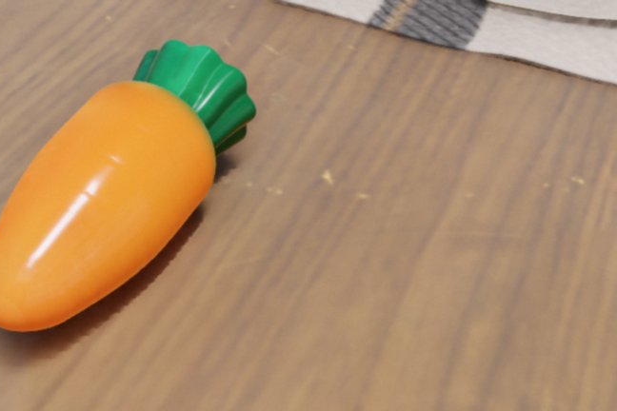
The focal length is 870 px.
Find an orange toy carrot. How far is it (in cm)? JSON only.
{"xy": [130, 183], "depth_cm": 19.7}
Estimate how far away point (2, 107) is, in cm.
27.0
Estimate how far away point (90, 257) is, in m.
0.190
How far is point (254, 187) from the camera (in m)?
0.247
